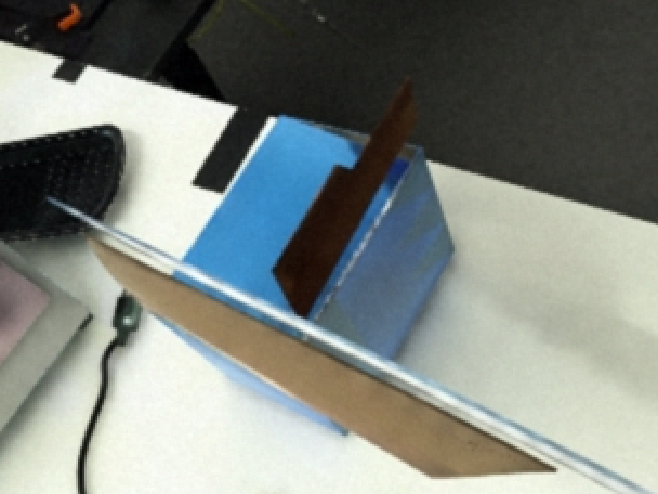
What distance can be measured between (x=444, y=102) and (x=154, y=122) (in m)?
1.031

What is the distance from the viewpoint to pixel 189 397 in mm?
705

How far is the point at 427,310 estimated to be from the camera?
2.223ft

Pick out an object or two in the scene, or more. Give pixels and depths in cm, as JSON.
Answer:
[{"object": "blue cardboard toy box", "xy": [321, 215], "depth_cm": 48.2}]

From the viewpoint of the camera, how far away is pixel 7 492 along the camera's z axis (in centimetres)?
71.2

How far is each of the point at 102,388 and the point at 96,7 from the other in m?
0.632

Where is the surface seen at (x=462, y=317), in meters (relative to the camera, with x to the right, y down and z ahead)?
(0.115, 0.062, 0.665)

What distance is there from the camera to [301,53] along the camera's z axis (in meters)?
2.039

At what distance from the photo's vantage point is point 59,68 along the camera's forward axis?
1.029 m

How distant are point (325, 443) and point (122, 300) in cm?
26.8

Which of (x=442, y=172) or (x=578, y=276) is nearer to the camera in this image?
(x=578, y=276)

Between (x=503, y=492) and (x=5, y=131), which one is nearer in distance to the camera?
(x=503, y=492)

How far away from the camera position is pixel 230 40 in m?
2.159

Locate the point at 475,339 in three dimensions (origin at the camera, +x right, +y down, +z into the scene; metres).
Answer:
(0.124, 0.079, 0.651)

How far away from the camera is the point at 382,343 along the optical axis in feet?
2.078

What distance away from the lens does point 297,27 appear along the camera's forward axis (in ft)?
6.879

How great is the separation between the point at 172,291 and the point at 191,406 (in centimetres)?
33.5

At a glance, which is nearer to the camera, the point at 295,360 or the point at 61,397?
the point at 295,360
